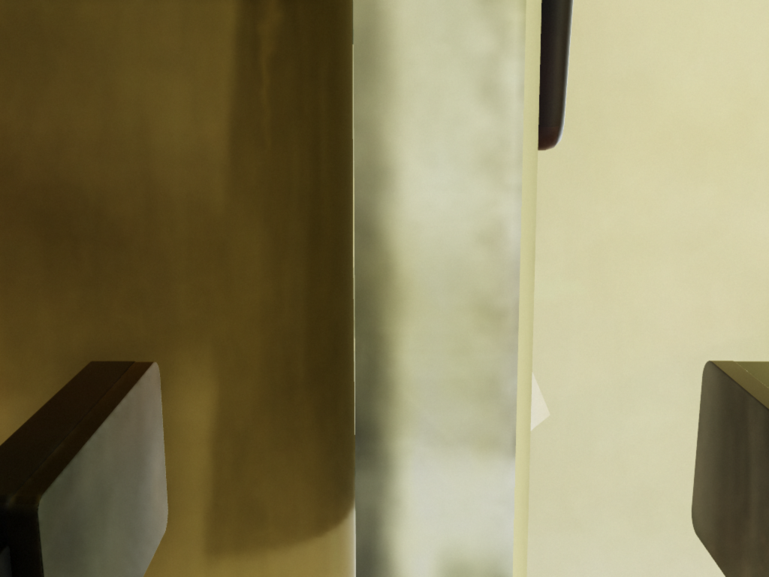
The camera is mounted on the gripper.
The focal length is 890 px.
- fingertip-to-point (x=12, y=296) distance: 2.7 inches
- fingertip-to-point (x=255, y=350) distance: 2.0 inches
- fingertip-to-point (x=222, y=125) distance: 2.3 inches
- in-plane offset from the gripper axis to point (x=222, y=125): left 1.2 inches; up 1.4 inches
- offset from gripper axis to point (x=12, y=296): left 2.5 inches; up 0.4 inches
